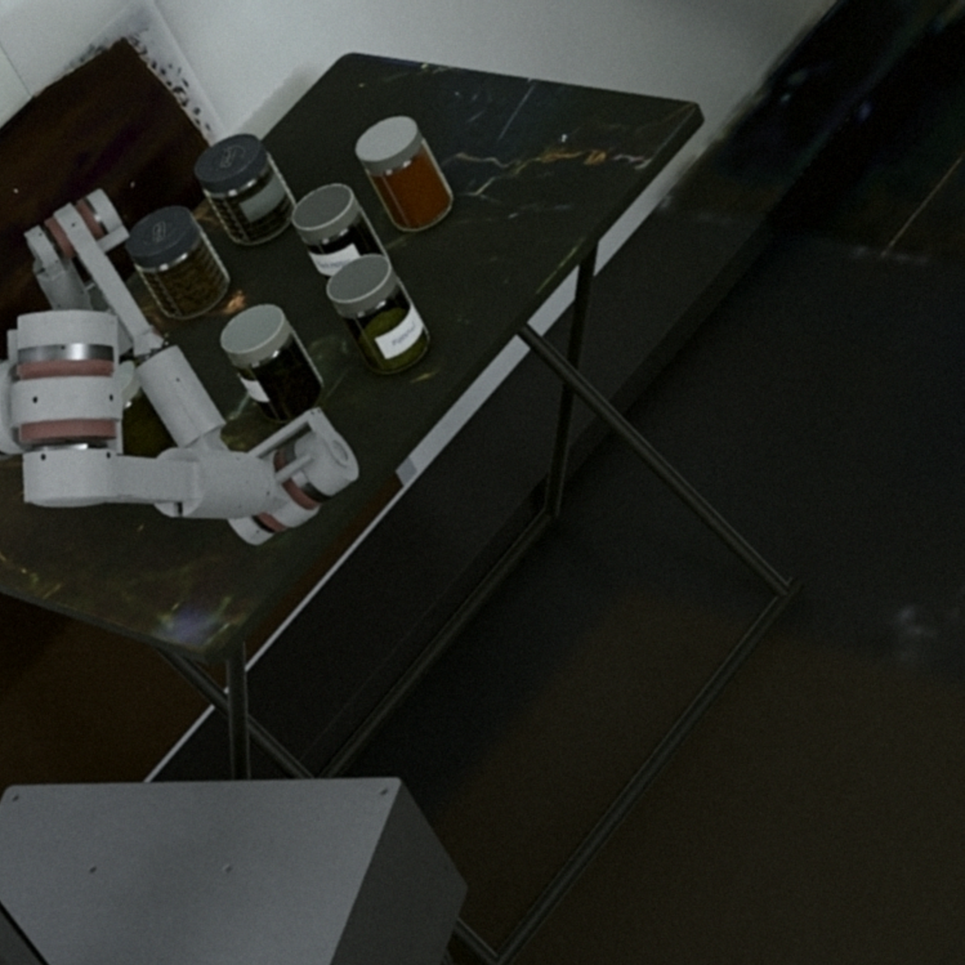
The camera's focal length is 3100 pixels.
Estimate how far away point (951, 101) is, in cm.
465.5
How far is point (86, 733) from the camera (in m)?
4.143
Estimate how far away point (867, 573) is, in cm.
399.8
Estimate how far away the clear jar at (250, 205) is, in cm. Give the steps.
Actual span ≈ 8.9 cm
Opposite edges: (222, 222), (286, 185)
Span in pixels = √((286 - 222)² + (222 - 185)²) = 74 px
Depth = focal length × actual span / span in pixels = 3100 × 8.9 / 74 = 372.8 cm
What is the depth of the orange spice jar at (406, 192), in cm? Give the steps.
Actual span ≈ 7.6 cm
Opposite edges: (384, 204), (441, 174)
Span in pixels = √((441 - 384)² + (204 - 174)²) = 64 px
Depth = focal length × actual span / span in pixels = 3100 × 7.6 / 64 = 368.1 cm
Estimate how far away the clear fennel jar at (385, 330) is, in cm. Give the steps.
Actual span ≈ 7.6 cm
Opposite edges: (356, 346), (417, 314)
Span in pixels = √((417 - 356)² + (346 - 314)²) = 69 px
Depth = focal length × actual span / span in pixels = 3100 × 7.6 / 69 = 341.4 cm
